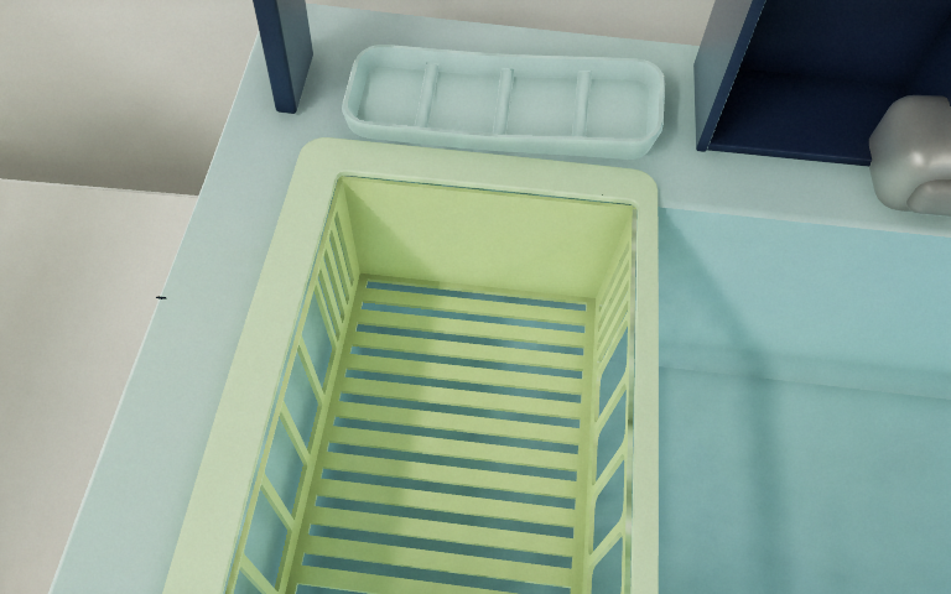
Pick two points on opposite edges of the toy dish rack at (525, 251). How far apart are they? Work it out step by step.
Actual size ≈ 13.1 cm
Edges: (231, 365), (658, 365)
Apparent size = 658 - 231 = 427 px
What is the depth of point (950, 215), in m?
0.299
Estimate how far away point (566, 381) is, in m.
0.325
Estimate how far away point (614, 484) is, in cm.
34.9
